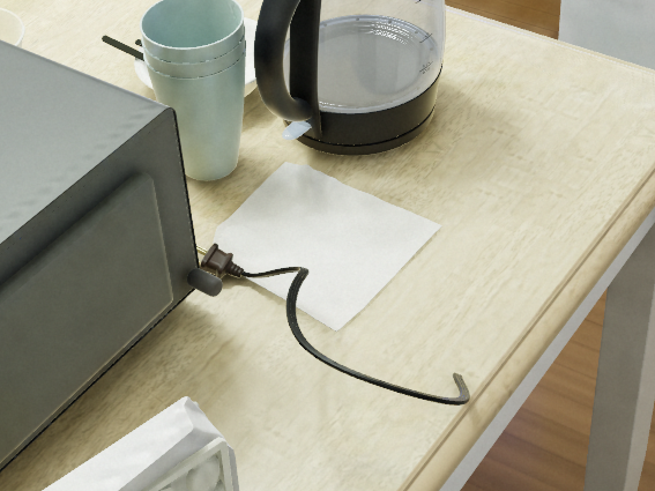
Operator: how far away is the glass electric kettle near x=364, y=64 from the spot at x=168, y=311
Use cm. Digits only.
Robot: 28.0
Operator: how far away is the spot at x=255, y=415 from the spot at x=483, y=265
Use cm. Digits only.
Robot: 24.3
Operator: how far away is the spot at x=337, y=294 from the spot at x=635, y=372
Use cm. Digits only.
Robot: 50.6
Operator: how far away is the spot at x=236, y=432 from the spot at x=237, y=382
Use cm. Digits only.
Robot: 5.0
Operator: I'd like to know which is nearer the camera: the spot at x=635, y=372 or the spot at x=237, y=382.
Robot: spot at x=237, y=382
